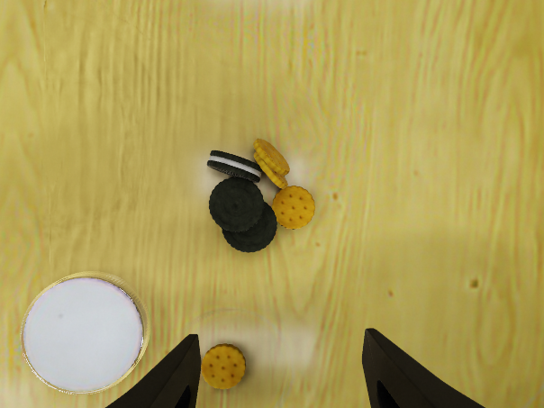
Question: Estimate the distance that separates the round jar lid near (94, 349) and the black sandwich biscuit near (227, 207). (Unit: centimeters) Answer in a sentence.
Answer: distance from the round jar lid near (94, 349) to the black sandwich biscuit near (227, 207) is roughly 14.2 centimeters

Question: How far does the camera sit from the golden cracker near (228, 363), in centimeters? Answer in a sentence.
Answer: The golden cracker near (228, 363) lies at roughly 25.5 centimeters from the camera.

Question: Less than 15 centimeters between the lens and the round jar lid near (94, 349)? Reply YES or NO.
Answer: NO

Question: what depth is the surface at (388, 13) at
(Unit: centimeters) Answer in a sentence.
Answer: The surface at (388, 13) sits 27.2 centimeters from the camera.

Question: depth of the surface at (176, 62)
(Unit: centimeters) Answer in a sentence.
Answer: In camera coordinates, the surface at (176, 62) has a depth of 25.6 centimeters.

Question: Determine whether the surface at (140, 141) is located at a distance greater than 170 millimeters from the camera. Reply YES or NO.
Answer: YES

